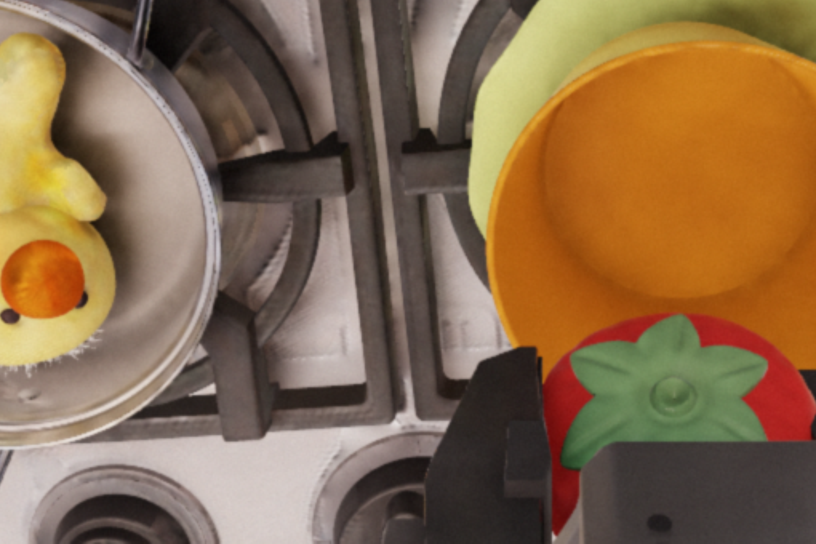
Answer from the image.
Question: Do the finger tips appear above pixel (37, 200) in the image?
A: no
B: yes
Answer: A: no

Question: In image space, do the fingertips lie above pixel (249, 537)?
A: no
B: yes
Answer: B: yes

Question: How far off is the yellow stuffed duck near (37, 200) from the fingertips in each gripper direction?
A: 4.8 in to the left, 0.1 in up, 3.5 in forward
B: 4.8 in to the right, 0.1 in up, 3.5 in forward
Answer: A: 4.8 in to the left, 0.1 in up, 3.5 in forward

